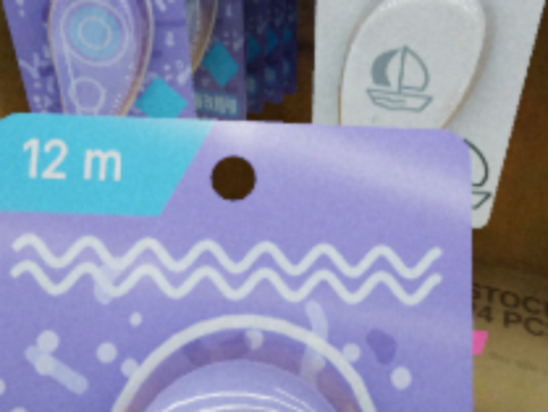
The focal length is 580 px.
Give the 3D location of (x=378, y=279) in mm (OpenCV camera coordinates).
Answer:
(16, 11, 91)

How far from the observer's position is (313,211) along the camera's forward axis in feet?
0.30

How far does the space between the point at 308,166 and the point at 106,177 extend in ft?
0.10

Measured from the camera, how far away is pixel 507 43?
0.630 feet

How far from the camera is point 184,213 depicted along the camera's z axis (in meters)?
0.09

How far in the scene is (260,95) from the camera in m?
0.35

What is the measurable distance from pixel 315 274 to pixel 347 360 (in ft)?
0.04

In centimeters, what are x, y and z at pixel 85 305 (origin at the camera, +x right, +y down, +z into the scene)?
(-2.9, 1.5, 8.7)

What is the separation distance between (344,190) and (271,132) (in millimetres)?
15

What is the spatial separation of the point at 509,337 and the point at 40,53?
12.31 inches

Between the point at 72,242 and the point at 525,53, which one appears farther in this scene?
the point at 525,53

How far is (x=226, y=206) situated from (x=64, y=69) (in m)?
0.17

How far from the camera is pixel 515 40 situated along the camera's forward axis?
0.626 ft

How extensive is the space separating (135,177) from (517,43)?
0.498ft

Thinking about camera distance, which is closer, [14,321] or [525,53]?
[14,321]

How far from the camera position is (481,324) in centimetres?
37.6

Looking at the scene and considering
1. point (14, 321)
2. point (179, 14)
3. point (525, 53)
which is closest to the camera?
point (14, 321)

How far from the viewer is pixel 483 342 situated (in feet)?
1.19

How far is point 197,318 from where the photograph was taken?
0.289ft

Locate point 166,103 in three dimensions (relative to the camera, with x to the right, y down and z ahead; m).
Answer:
(-0.049, -0.046, 0.257)

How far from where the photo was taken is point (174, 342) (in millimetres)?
88

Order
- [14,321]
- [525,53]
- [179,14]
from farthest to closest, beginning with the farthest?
[179,14]
[525,53]
[14,321]

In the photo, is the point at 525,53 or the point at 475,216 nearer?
the point at 525,53
